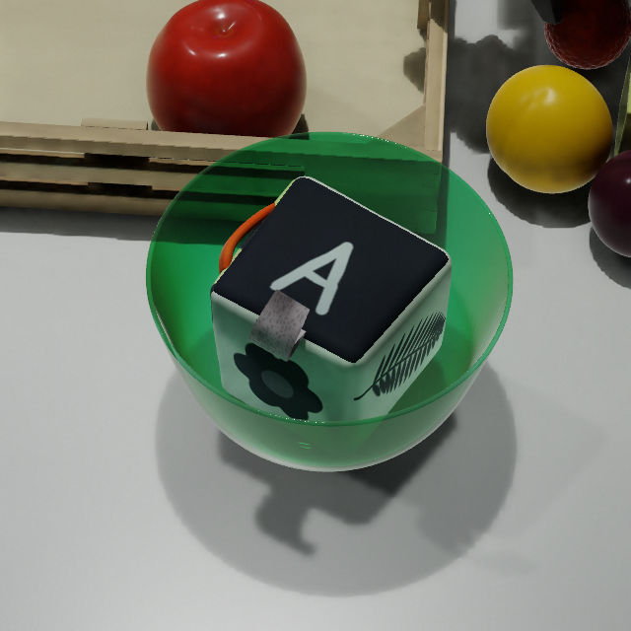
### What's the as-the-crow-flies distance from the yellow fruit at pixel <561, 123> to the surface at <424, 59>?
11.2 cm

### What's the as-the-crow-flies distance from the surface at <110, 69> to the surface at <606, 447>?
31.8 cm

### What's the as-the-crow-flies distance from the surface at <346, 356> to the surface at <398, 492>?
8.8 cm

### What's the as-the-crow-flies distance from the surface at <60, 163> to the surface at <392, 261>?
18.7 cm

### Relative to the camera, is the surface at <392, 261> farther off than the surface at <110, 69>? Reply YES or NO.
NO

